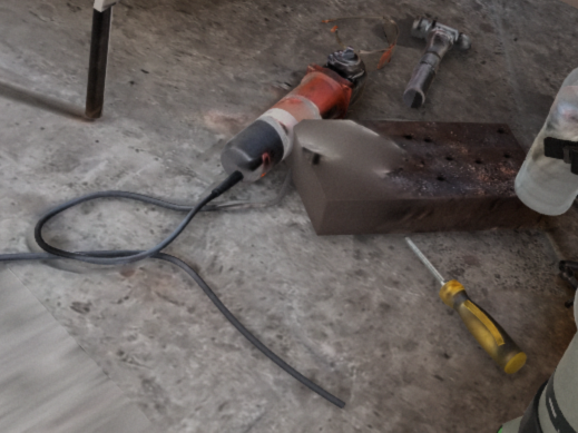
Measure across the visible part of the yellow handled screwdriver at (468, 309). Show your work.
Real span ≈ 20.6 cm
Opposite edges: (404, 236), (520, 369)
Span in pixels = √((520 - 404)² + (369 - 236)²) = 176 px
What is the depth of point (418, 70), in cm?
139.0
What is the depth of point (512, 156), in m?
1.23
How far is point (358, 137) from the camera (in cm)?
117.5
